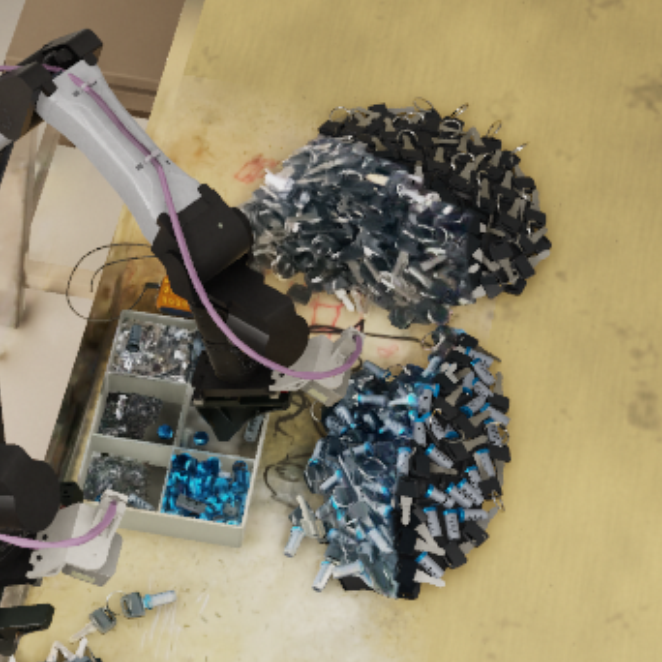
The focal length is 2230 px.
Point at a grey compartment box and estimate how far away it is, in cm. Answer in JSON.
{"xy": [180, 442], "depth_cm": 239.8}
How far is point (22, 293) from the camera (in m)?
3.504
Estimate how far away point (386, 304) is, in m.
2.469
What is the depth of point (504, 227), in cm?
250.0
